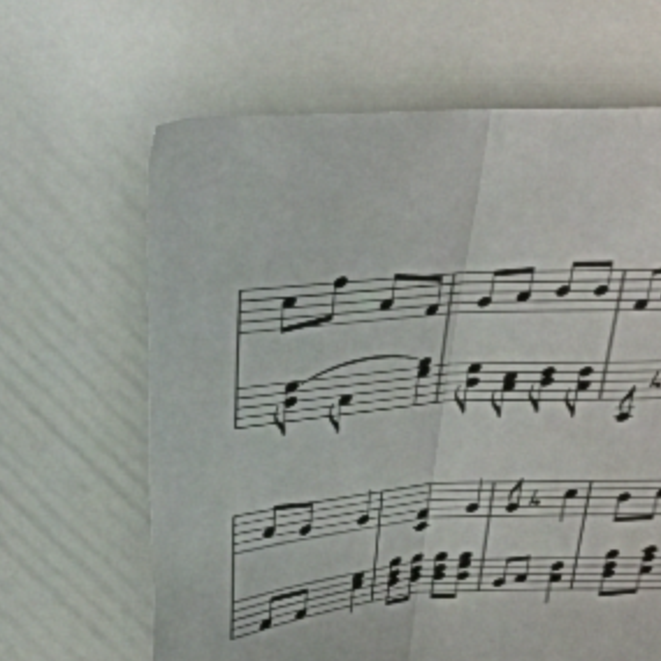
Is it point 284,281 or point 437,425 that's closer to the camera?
Point 284,281 is in front.
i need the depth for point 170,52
Approximately 0.145 meters.
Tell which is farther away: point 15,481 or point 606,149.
I think point 15,481.
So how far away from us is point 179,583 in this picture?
Maybe 0.140 meters.
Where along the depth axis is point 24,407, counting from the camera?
Roughly 0.164 meters from the viewpoint.
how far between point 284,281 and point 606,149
roughly 0.054 meters
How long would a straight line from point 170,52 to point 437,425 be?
The distance is about 0.079 meters.
